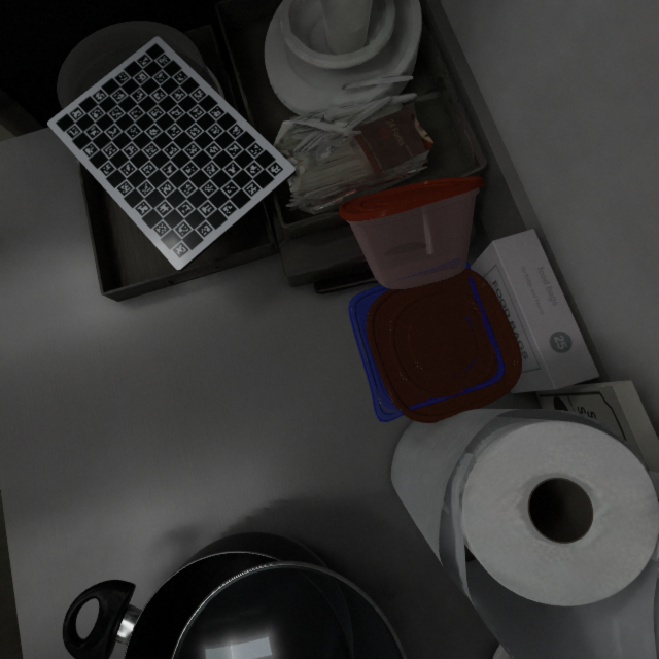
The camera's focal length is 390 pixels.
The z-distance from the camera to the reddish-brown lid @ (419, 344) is 18.8 inches.
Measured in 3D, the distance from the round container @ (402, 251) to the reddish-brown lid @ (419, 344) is 4.6 inches.
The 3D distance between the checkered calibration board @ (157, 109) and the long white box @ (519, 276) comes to 20.5 inches.
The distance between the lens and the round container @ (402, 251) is 16.9 inches.
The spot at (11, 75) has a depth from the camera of 25.1 inches.
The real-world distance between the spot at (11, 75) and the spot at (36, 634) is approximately 32.7 inches.
